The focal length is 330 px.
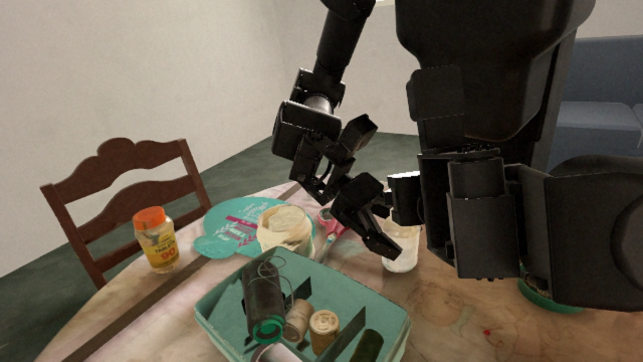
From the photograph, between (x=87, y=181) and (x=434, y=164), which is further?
(x=87, y=181)

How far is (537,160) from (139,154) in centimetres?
99.9

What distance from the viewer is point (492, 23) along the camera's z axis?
0.453 m

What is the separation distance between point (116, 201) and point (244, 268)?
62.7 centimetres

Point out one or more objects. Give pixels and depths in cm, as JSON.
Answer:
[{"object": "clear bottle", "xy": [165, 256], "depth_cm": 55.0}, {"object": "beige thread spool", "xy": [294, 326], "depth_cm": 39.9}, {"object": "tan thread spool", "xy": [330, 329], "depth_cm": 37.6}, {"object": "wooden chair", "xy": [90, 170], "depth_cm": 82.7}, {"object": "ruler", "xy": [84, 351], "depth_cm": 44.0}, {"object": "large black thread cone", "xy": [265, 323], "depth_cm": 35.8}]

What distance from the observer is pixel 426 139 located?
11.81 inches

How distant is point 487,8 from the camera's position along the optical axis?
449 millimetres

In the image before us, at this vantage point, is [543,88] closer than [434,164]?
No

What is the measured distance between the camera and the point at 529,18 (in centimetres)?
42.1

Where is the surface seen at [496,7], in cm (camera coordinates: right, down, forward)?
(23.6, -23.3, 44.1)

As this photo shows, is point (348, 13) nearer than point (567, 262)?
No

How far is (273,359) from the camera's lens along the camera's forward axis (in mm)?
352

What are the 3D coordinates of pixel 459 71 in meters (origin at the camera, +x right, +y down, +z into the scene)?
(0.127, -0.100, 0.301)

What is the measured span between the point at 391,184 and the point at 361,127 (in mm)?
123

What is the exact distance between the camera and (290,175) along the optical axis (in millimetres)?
577

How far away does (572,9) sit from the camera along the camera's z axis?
1.377 ft

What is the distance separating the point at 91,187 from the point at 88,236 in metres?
0.128

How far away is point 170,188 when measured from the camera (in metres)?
0.985
